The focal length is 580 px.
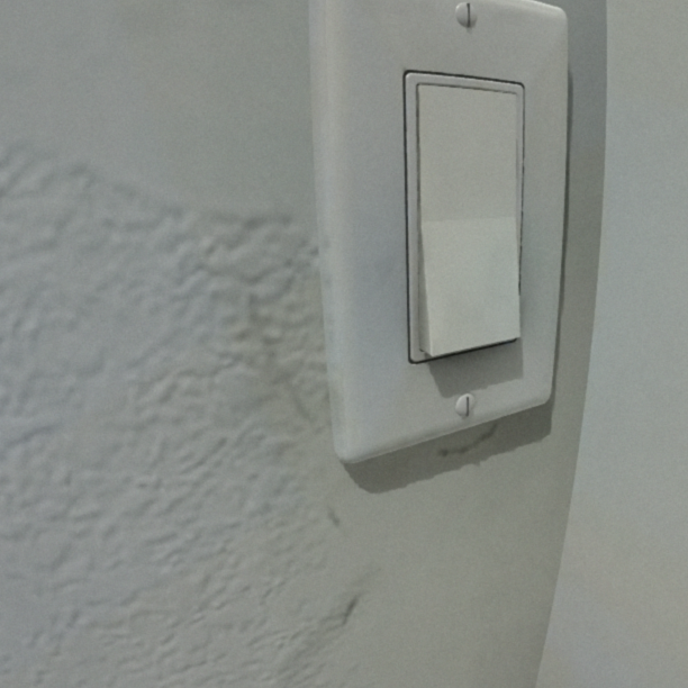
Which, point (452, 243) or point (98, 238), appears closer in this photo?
point (98, 238)

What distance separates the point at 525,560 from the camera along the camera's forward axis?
7.59 inches

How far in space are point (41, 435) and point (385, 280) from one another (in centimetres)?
7.9

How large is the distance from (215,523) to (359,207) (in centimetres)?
7.8

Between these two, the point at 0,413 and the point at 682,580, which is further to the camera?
the point at 682,580

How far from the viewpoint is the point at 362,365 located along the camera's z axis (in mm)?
129

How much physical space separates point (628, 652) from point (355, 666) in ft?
0.343

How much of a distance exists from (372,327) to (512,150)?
0.054 meters

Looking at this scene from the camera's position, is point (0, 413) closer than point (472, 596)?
Yes

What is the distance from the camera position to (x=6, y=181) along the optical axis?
0.091 metres

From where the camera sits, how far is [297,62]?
0.109 m

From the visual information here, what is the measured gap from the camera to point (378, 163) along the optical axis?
11.6 centimetres

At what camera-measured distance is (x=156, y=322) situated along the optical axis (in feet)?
0.366

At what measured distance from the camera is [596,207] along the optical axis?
0.158 m

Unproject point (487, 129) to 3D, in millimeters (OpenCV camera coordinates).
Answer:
(31, -50, 124)

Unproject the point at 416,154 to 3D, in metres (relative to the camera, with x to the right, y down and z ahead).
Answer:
(0.015, -0.041, 0.119)

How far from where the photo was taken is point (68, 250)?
10.0 cm
